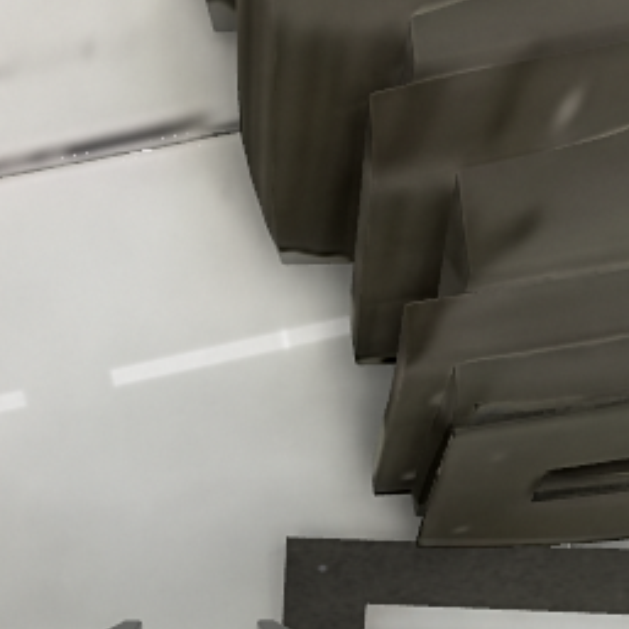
- The spot at (x=409, y=13) and the spot at (x=395, y=547): which of them is farther from the lens?
= spot at (x=395, y=547)
- Say the depth of the dark slotted strip near (x=338, y=591). (in mm) Leave out the unit.
= 151
- From this vantage point, how far off is the spot at (x=441, y=444)? (in mm) Leave out the unit.
= 132
